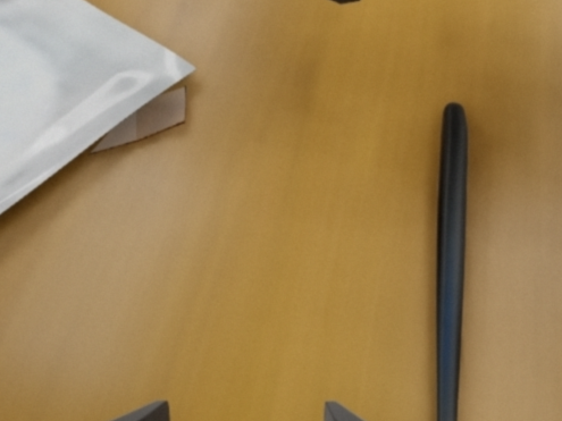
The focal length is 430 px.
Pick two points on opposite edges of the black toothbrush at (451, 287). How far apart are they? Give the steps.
Physical span ≈ 1.0 cm
Edge pixels: (436, 287), (464, 287)
Span in pixels = 464 - 436 = 28 px
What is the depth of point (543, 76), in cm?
21.7
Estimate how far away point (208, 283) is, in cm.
17.7
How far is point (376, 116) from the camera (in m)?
0.209
